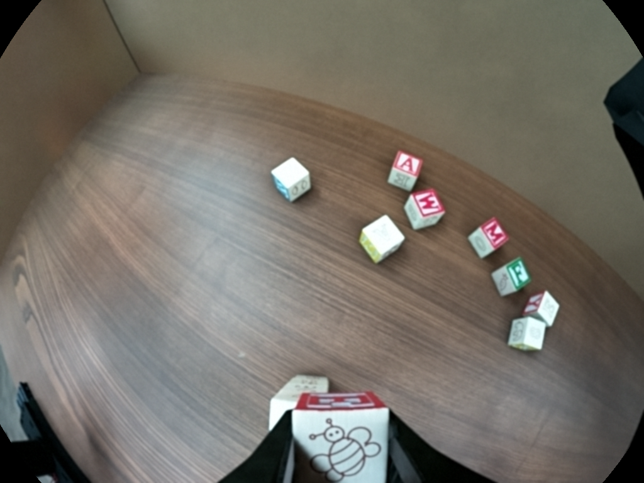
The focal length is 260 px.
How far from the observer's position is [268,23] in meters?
0.260

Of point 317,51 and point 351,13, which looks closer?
point 351,13

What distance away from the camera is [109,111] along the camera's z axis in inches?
16.52

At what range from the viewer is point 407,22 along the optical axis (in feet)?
0.623

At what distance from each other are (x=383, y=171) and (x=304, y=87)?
7.48 inches

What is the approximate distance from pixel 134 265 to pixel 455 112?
45.1 cm

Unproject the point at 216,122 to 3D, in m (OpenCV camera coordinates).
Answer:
(-0.169, -0.191, 0.356)

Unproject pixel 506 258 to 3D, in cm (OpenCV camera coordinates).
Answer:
(23.0, 2.1, 26.0)

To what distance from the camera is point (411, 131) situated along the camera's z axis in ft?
1.074

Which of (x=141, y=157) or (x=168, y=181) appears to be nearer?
(x=168, y=181)

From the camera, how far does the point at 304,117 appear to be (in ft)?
1.148

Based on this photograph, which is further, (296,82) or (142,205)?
(296,82)

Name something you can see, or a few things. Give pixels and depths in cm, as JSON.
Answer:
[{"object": "red letter block", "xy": [422, 207], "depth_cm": 25.4}, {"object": "white block", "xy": [290, 183], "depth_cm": 26.6}, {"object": "green topped letter block", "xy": [511, 275], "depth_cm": 22.1}]

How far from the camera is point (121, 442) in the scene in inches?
7.00

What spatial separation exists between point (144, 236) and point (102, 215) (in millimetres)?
120

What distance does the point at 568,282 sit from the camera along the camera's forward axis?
0.241 m

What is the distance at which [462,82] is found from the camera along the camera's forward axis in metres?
0.220

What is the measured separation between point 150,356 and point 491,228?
0.414 meters
